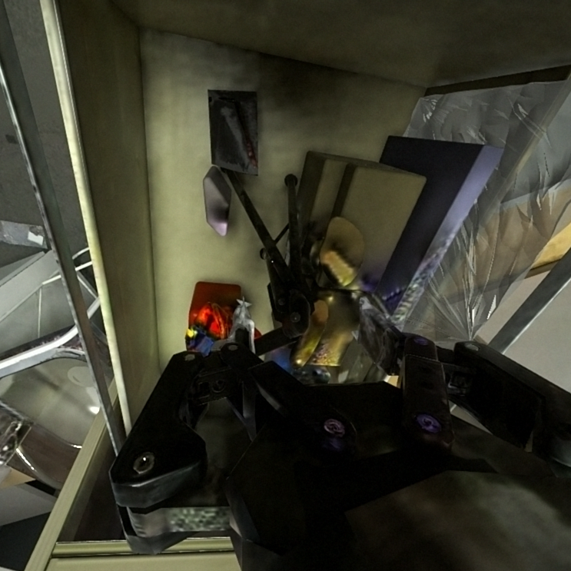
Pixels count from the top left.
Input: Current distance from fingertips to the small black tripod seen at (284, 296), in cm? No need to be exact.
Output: 2 cm
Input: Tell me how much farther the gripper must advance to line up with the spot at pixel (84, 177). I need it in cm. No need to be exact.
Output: 4 cm
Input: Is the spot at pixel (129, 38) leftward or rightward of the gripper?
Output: Left
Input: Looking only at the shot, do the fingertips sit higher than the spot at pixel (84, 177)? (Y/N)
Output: N
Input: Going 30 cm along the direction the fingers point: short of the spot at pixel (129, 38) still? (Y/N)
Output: N
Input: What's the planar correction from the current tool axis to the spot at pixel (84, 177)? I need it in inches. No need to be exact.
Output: Left by 6 in, then up by 3 in
